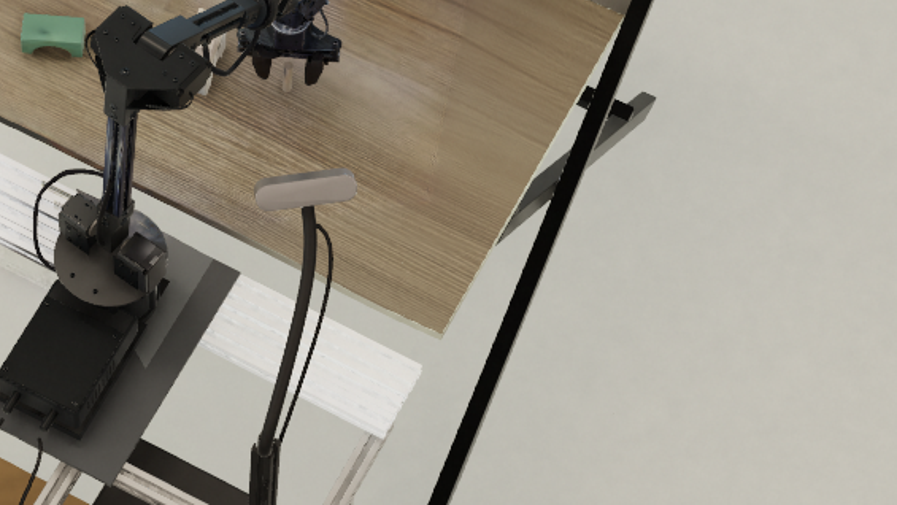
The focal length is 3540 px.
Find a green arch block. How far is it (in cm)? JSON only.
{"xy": [70, 29], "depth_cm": 354.7}
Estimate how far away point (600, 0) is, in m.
3.620
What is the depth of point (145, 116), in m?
3.535
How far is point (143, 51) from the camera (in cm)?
314.3
